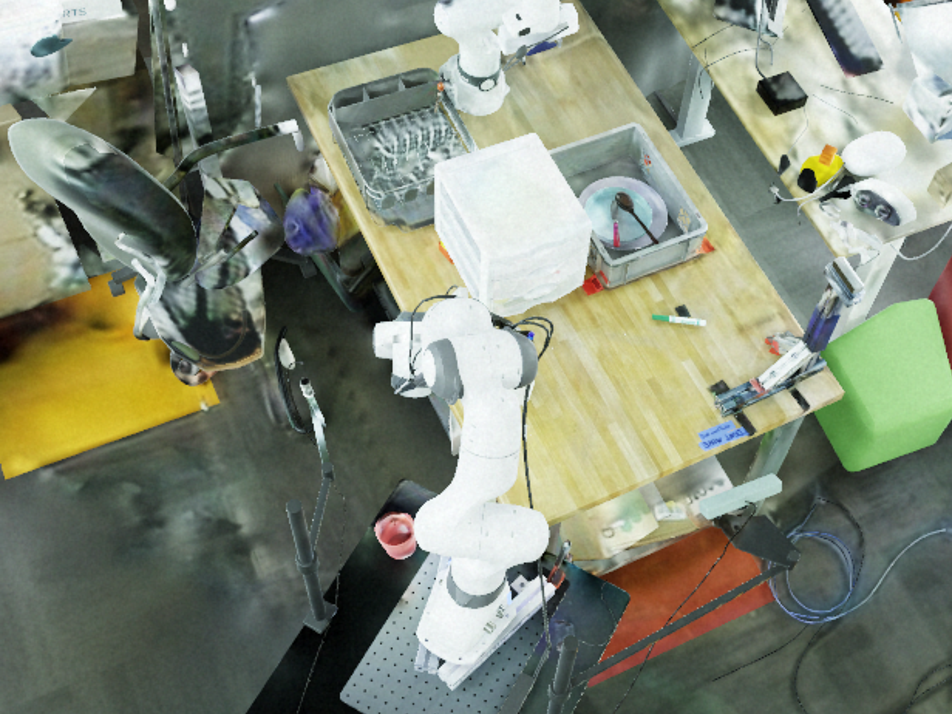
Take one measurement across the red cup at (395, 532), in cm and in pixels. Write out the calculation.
Physical span ≈ 11.1 cm
Edges: (395, 510), (395, 559)
Span in pixels = 559 - 510 = 49 px
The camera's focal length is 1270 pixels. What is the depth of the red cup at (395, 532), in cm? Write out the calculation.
Depth = focal length × physical span / span in pixels = 1270 × 11.1 / 49 = 287.7 cm
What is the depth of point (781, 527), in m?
3.78
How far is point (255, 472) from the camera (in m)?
3.72
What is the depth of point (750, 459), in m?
3.90
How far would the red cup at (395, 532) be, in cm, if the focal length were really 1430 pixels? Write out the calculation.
Depth = focal length × physical span / span in pixels = 1430 × 11.1 / 49 = 323.9 cm
